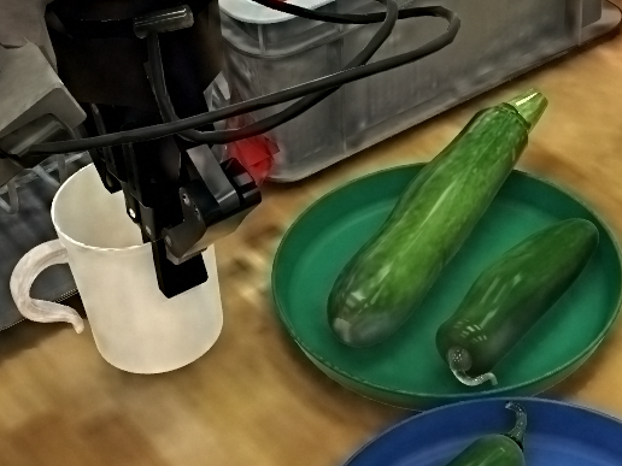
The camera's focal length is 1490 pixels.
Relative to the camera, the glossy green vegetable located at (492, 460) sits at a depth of 0.657 meters.
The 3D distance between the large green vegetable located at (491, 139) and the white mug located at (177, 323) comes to 0.217 meters.
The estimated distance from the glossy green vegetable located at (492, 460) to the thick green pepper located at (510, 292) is 0.107 meters.
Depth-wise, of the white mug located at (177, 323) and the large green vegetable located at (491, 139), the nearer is the white mug.
